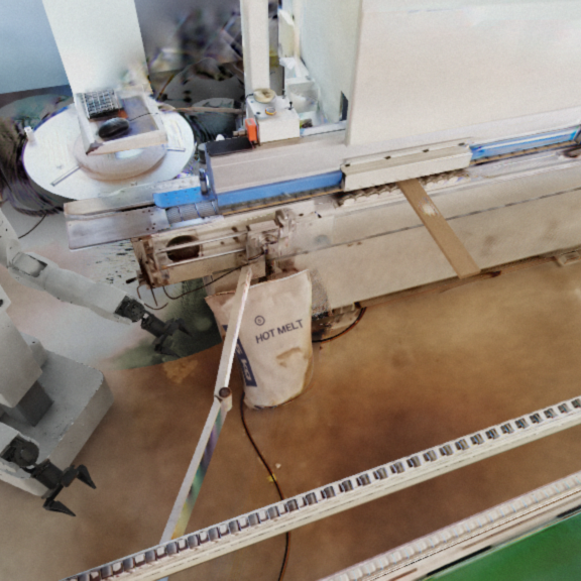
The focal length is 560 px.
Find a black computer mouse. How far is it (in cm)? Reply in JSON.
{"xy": [111, 126], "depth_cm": 182.3}
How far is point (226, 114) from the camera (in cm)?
313.9
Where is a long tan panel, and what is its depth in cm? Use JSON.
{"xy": [429, 220], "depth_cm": 212.6}
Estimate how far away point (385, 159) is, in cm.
215.6
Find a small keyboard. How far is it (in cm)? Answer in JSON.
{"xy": [98, 103], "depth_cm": 191.6}
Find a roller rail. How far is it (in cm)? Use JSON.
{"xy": [401, 470], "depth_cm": 149.8}
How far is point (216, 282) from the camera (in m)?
2.336
